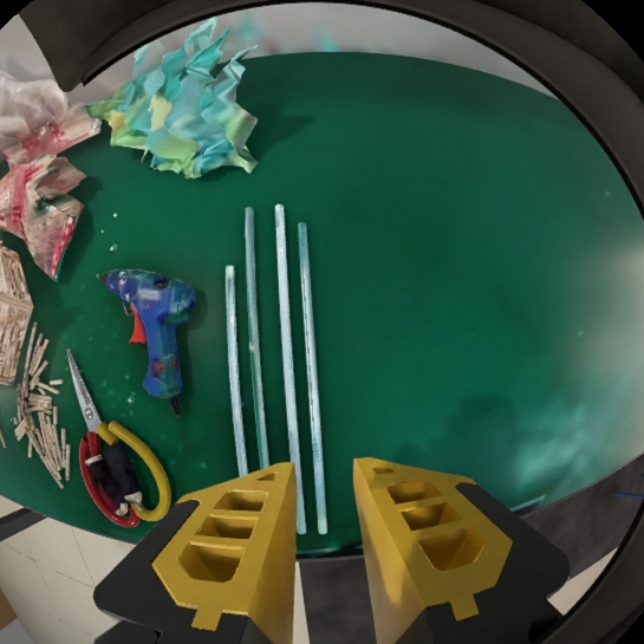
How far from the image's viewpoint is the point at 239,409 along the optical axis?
233 mm

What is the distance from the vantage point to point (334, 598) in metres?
0.849

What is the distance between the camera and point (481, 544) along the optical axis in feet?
0.121

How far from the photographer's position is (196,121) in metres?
0.230

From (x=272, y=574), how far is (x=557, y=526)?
1713mm

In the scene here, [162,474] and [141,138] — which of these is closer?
[162,474]

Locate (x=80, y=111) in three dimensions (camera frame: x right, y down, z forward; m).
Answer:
(-0.313, -0.288, 0.234)

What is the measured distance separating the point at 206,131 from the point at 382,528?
32.7 cm

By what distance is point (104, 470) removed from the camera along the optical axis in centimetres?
21.1

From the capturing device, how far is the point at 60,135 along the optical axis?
0.242 meters

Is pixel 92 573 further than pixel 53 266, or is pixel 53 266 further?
pixel 92 573

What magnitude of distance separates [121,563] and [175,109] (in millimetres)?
330

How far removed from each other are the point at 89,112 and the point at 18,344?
0.294 m

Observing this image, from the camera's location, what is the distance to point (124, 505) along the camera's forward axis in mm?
203

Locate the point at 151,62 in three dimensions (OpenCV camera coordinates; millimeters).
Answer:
(-185, -299, 208)

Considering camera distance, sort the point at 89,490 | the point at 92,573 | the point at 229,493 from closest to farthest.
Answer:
the point at 229,493 → the point at 89,490 → the point at 92,573

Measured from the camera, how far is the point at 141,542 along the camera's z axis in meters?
0.038
